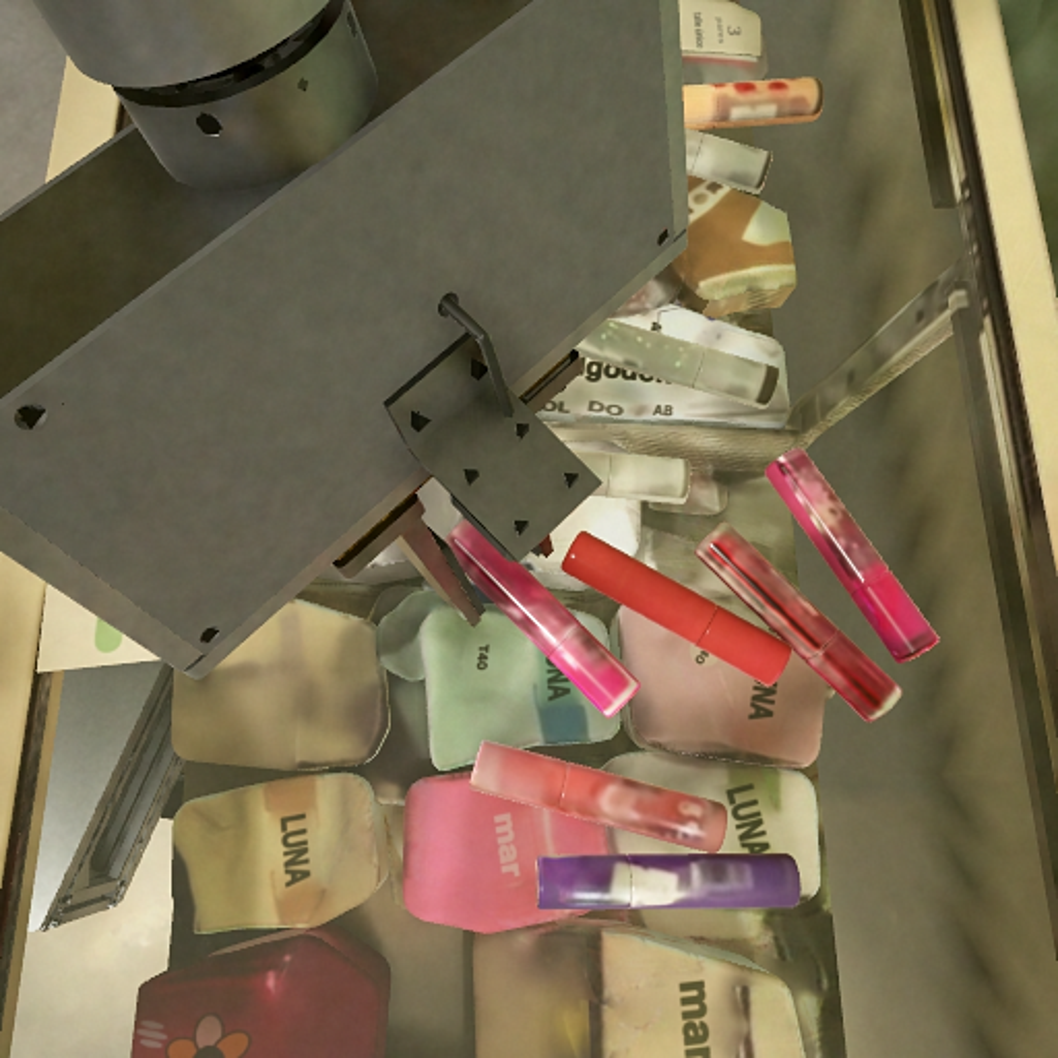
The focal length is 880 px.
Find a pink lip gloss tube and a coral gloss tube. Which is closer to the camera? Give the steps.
Pink lip gloss tube: pixel (802, 474), depth ≈ 32.5 cm
Coral gloss tube: pixel (635, 800), depth ≈ 29.0 cm
Comparison: 29.0 < 32.5
Answer: coral gloss tube
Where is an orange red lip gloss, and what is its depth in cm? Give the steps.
Location: (682, 604)
Edges: (568, 547), (708, 625)
Apparent size = sqrt((708 - 568)^2 + (625 - 547)^2) = 160 px
True size ≈ 5.6 cm
Depth = focal length * true size / apparent size = 880 * 5.6 / 160 = 30.8 cm
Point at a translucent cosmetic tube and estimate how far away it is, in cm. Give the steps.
Location: (666, 348)
Edges: (633, 371), (645, 328)
Apparent size = sqrt((645 - 633)^2 + (371 - 328)^2) = 45 px
True size ≈ 1.7 cm
Depth = focal length * true size / apparent size = 880 * 1.7 / 45 = 33.2 cm
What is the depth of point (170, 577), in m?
0.171
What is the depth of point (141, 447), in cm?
14.9
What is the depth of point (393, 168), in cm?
15.2
